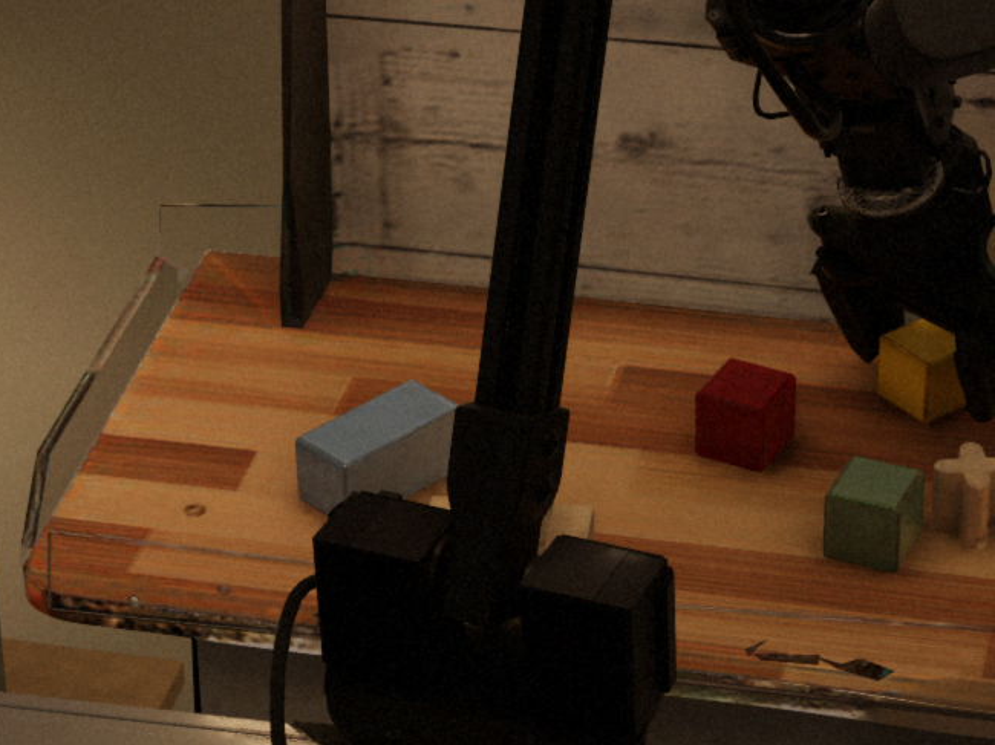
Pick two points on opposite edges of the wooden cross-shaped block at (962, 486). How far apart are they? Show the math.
Physical size ≈ 3.5 cm
Edges: (962, 445), (962, 538)
Apparent size = 538 - 445 = 93 px
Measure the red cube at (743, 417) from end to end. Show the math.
Physical size ≈ 4.0 cm
Edges: (731, 464), (757, 365)
Apparent size = sqrt((757 - 731)^2 + (464 - 365)^2) = 102 px
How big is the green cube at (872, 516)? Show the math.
Physical size ≈ 4.0 cm
Edges: (862, 565), (885, 462)
Apparent size = sqrt((885 - 862)^2 + (565 - 462)^2) = 106 px
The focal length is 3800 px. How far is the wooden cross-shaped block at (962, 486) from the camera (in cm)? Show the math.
Distance = focal length * physical size / apparent size = 3800 * 3.5 / 93 = 143.0 cm
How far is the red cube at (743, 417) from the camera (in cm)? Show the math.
Distance = focal length * physical size / apparent size = 3800 * 4.0 / 102 = 149.0 cm
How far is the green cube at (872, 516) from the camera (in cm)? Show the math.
Distance = focal length * physical size / apparent size = 3800 * 4.0 / 106 = 143.4 cm
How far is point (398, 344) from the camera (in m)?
1.550
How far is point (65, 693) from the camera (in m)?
2.226
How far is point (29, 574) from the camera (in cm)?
142.1
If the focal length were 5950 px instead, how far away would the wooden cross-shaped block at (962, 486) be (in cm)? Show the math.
Distance = focal length * physical size / apparent size = 5950 * 3.5 / 93 = 223.9 cm
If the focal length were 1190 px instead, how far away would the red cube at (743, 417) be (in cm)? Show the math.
Distance = focal length * physical size / apparent size = 1190 * 4.0 / 102 = 46.7 cm
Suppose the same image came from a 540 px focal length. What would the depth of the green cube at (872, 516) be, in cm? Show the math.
Distance = focal length * physical size / apparent size = 540 * 4.0 / 106 = 20.4 cm
